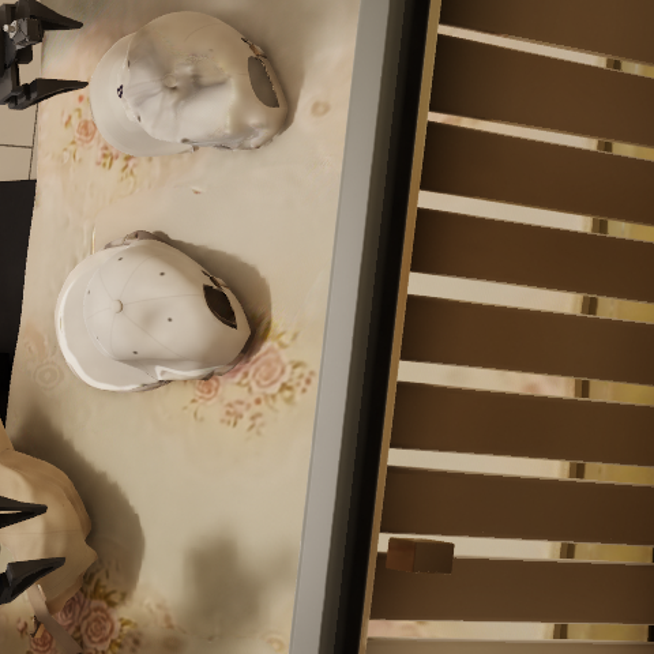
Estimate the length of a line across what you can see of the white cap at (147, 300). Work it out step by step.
Physical size ≈ 16.6 cm
Edges: (138, 241), (161, 379)
Apparent size = √((161 - 138)² + (379 - 241)²) = 140 px
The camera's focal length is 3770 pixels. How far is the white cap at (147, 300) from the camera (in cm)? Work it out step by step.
Distance from the camera = focal length · physical size / apparent size = 3770 · 16.6 / 140 = 447.0 cm
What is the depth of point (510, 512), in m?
3.748
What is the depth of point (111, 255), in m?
4.445
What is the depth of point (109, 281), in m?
4.316
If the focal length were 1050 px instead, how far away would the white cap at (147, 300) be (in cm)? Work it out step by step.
Distance from the camera = focal length · physical size / apparent size = 1050 · 16.6 / 140 = 124.5 cm
